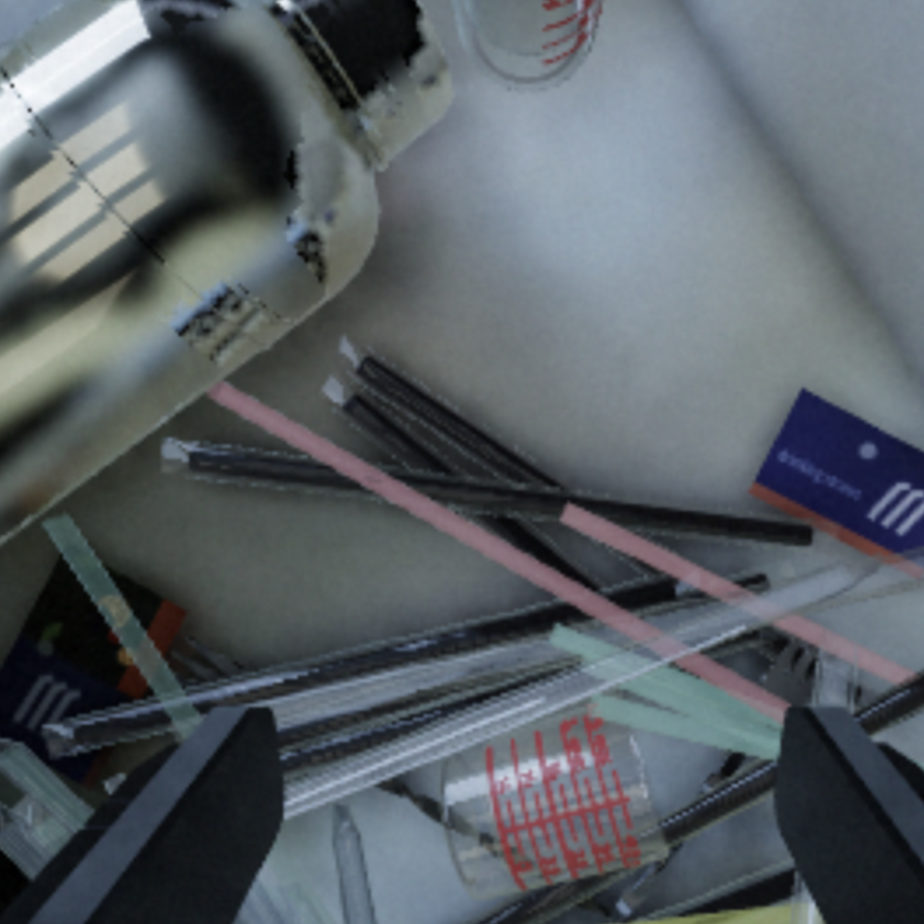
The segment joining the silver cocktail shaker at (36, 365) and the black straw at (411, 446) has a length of 9 centimeters.
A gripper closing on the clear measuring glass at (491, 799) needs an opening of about 5 centimeters.
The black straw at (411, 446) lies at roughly 18 centimeters from the camera.
